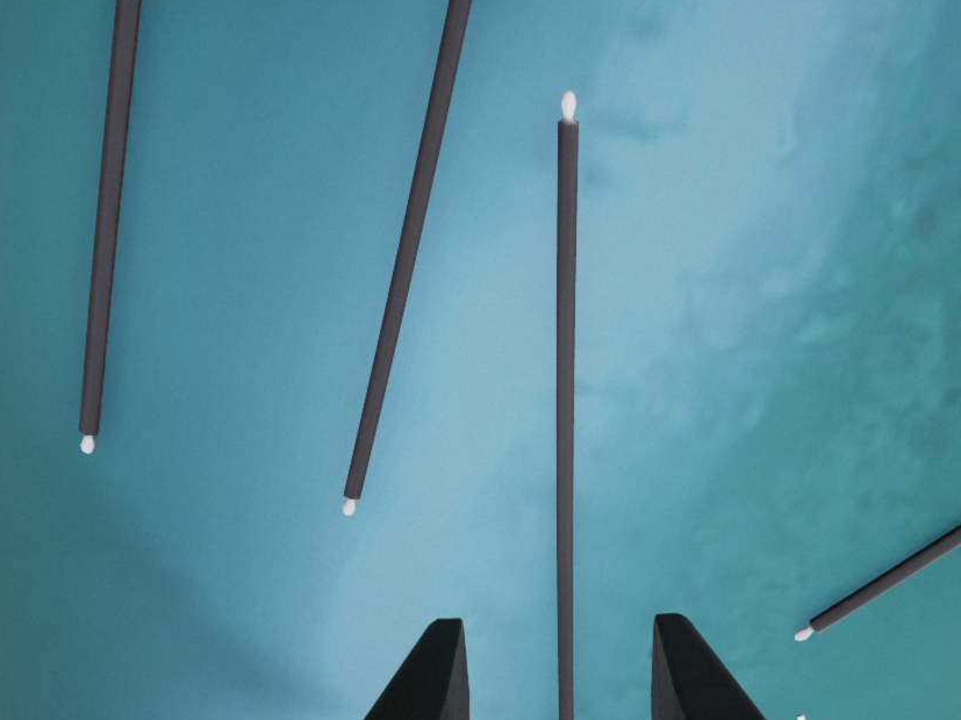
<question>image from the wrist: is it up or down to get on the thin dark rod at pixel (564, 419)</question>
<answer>Up.</answer>
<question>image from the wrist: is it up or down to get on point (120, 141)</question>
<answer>Up.</answer>
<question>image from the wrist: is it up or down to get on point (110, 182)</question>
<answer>Up.</answer>
